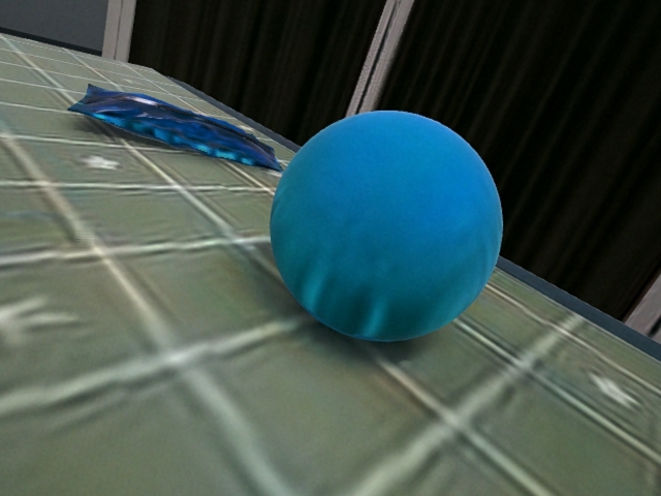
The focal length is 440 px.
pixel <327, 250> depth (from camera): 4.0in
camera depth of the blue ball seen at <377, 236>: 3.8in
closer to camera (the blue snack packet seen at <231, 148> vs pixel <234, 293>): pixel <234, 293>
farther item, pixel <174, 173> vs pixel <115, 13>: pixel <115, 13>
pixel <437, 310> depth from viewpoint: 4.2in
the blue ball seen at <377, 236> to the blue snack packet seen at <231, 148> straight line: 6.7in
Euclidean pixel <174, 173>–pixel <115, 13>: 31.2in
